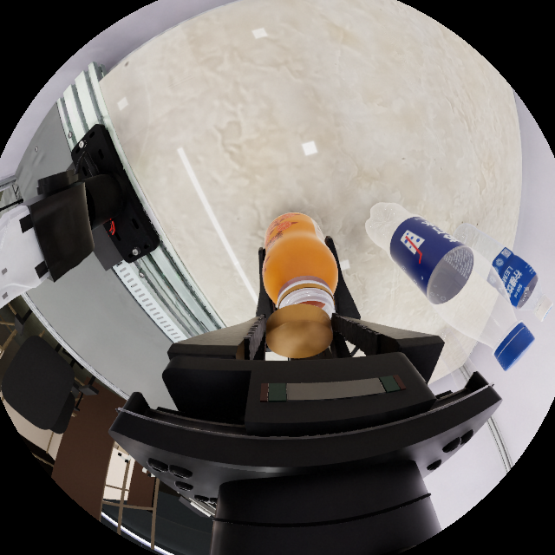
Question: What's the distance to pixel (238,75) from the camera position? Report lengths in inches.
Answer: ~5.8 inches

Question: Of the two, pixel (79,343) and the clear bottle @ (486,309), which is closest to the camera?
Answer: the clear bottle @ (486,309)

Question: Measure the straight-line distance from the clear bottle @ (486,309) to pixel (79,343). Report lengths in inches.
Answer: ~30.7 inches

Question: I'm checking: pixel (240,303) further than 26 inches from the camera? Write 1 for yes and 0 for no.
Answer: 0

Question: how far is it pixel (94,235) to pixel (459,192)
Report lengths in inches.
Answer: ~22.4 inches

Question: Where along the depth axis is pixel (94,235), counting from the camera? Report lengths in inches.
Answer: ~9.0 inches

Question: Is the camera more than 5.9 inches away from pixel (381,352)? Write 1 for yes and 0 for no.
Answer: 0

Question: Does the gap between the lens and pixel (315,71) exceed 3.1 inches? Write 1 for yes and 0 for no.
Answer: 1

